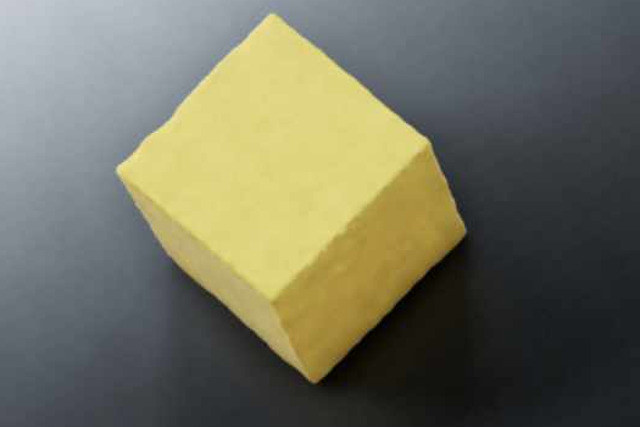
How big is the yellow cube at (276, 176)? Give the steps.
Actual size ≈ 4.7 cm
Edge pixels: (191, 92), (400, 298)
Size in pixels = √((400 − 191)² + (298 − 92)²) = 293 px
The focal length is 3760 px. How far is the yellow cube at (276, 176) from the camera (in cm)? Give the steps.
Distance = focal length × actual size ÷ size in pixels = 3760 × 4.7 ÷ 293 = 60.3 cm
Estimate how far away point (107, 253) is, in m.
0.612
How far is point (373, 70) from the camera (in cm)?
61.5
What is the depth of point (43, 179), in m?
0.621
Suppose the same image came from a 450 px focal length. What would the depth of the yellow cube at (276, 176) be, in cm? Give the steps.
Distance = focal length × actual size ÷ size in pixels = 450 × 4.7 ÷ 293 = 7.2 cm
